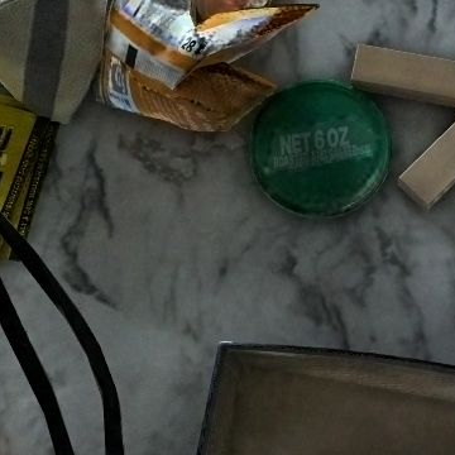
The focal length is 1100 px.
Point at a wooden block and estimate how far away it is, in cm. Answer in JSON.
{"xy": [381, 67], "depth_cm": 66.9}
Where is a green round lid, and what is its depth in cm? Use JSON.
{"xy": [303, 137], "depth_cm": 67.2}
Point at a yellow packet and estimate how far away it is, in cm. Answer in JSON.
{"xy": [23, 216], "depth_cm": 67.9}
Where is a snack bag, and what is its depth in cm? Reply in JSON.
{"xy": [145, 53], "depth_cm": 62.3}
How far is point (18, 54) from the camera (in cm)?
64.8
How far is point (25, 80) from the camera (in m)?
0.661
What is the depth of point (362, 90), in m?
0.683
